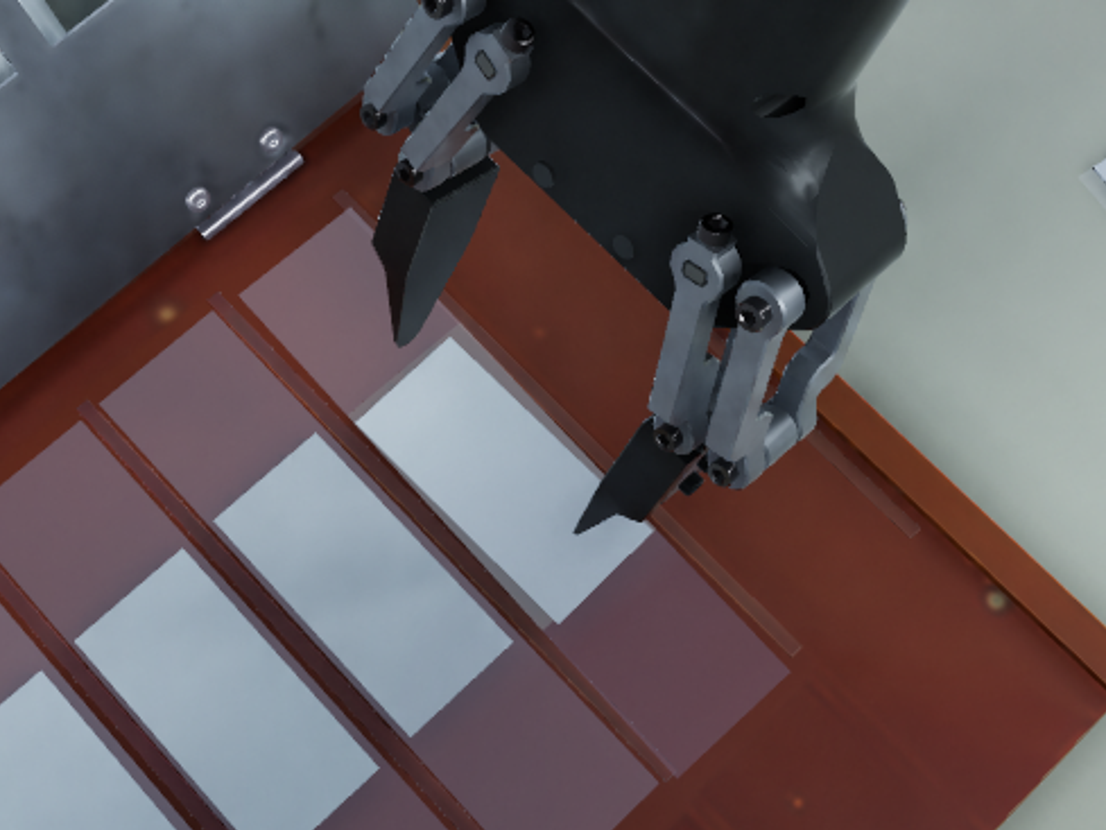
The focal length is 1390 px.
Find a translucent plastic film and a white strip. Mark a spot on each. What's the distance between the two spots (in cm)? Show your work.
Translucent plastic film: pixel (679, 623), depth ≈ 35.4 cm
White strip: pixel (439, 415), depth ≈ 36.7 cm
Offset across the image ≈ 8.2 cm
Depth offset = 36.7 − 35.4 = 1.3 cm
Distance = √(offset across the image² + depth offset²) = √(8.2² + 1.3²) = 8.3 cm
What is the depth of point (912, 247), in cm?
40.0
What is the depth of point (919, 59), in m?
0.416
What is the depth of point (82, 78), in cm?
34.0
